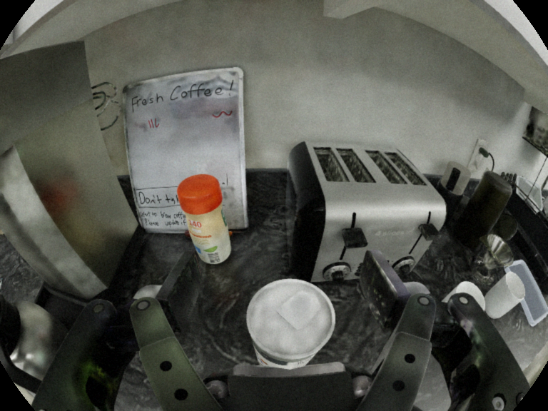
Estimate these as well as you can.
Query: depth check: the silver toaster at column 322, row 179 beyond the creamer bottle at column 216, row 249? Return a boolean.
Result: false
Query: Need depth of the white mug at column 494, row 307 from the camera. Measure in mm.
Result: 255 mm
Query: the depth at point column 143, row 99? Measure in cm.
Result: 36.9 cm
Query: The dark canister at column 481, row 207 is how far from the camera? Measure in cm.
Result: 37.3 cm
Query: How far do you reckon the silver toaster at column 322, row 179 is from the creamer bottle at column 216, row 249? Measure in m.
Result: 0.227 m
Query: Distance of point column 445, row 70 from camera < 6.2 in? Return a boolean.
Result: false
